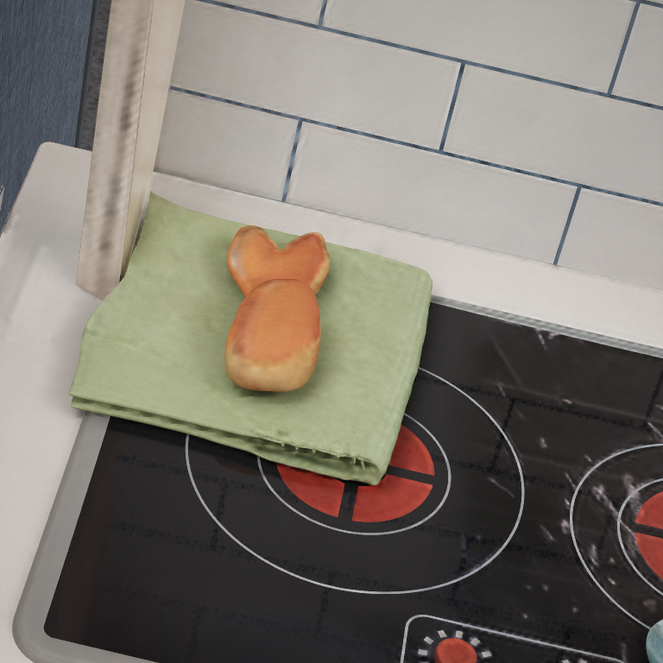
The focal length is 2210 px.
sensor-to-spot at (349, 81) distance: 0.747 metres
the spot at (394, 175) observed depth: 0.769 metres
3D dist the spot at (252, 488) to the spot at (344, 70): 0.160 metres
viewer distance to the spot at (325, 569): 0.644 metres
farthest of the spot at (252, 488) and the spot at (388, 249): The spot at (388, 249)
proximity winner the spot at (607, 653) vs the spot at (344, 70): The spot at (607, 653)
